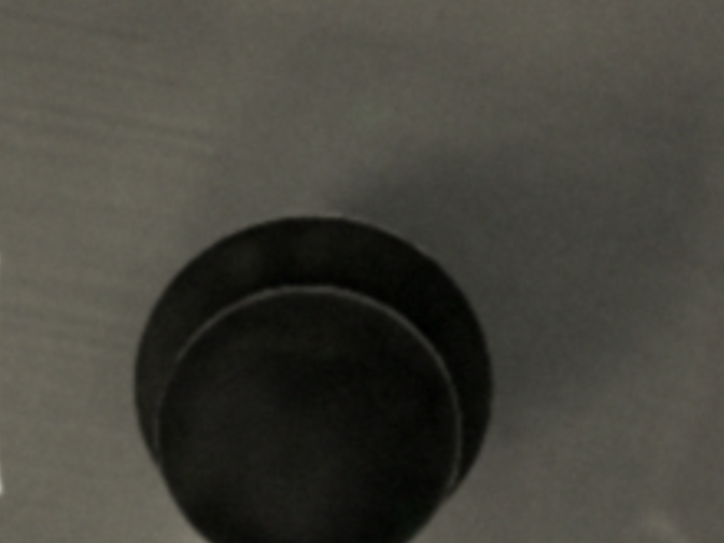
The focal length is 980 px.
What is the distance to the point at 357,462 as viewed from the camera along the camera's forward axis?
137mm

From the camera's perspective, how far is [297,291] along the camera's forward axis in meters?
0.139

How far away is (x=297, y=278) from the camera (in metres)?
0.154

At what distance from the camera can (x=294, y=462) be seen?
0.137m

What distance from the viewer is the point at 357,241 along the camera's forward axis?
0.511ft

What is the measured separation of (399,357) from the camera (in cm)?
13.7

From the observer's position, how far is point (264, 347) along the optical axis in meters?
0.135
